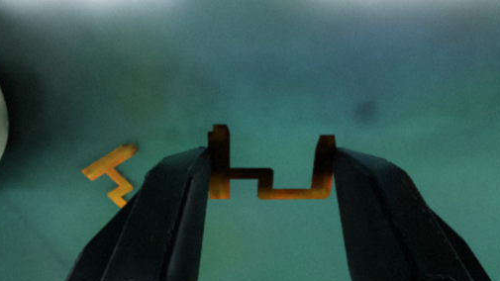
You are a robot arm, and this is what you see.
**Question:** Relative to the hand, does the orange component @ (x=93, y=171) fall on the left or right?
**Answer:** Left

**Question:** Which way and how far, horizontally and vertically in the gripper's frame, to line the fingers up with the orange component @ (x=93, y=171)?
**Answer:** 6.7 centimeters to the left, 2.8 centimeters down

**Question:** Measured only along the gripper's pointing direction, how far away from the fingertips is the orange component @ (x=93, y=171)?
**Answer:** 3.7 centimeters

